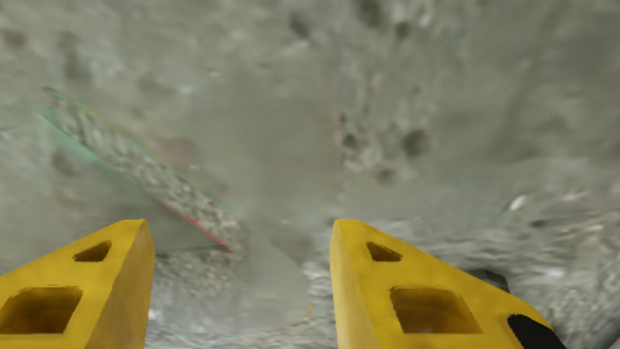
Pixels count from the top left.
**Question:** depth from camera for the surface at x=220, y=239
Roughly is fine.
**Answer:** 8 in from the camera.

**Question:** Tell me the distance from the viewpoint to the surface at x=131, y=92. Roughly is fine.
**Answer:** That's 6 in.

**Question:** Report the depth value at the surface at x=112, y=253. Roughly is fine.
**Answer:** About 3 in.

**Question:** need distance the surface at x=220, y=239 to the surface at x=131, y=92
Roughly is fine.
**Answer:** Around 3 in.

**Question:** Is the surface at x=566, y=320 more distant from the camera than 8 in?
**Answer:** Yep

**Question:** I'd like to know the distance between the surface at x=544, y=147 and the surface at x=10, y=26. Roughly is fine.
**Answer:** I get 7 in.

